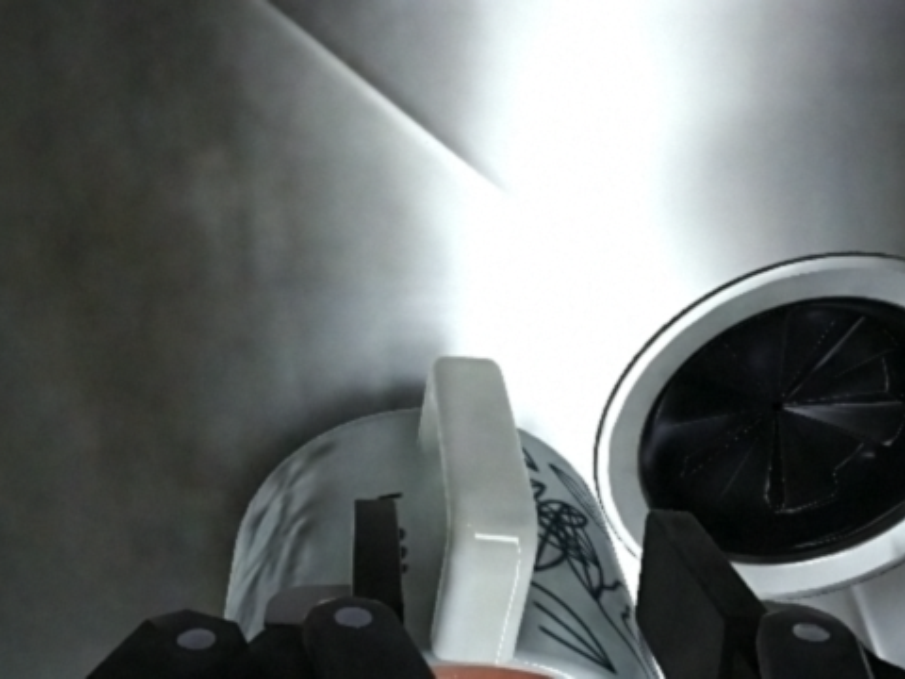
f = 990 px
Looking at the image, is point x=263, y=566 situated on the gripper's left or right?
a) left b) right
a
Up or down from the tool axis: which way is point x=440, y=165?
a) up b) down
a
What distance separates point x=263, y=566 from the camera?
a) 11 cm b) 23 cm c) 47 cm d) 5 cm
b
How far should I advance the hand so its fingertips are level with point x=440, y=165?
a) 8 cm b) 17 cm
a
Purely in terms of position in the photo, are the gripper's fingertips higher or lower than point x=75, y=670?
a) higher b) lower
a
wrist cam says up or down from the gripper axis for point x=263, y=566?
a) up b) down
b
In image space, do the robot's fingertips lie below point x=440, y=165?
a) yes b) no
a
